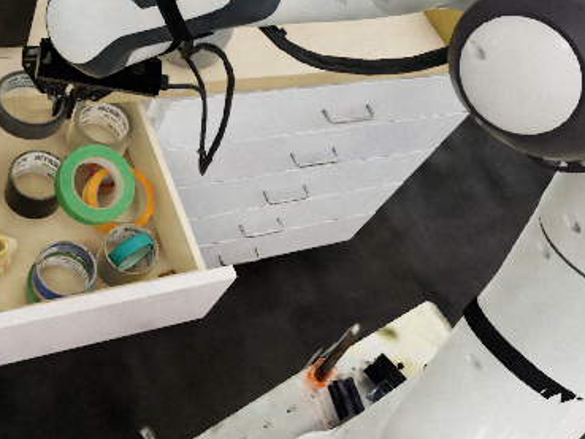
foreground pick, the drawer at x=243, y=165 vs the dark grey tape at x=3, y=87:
the dark grey tape
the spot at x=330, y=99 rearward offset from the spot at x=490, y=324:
0.80 m
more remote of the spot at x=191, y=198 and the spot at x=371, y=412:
the spot at x=191, y=198
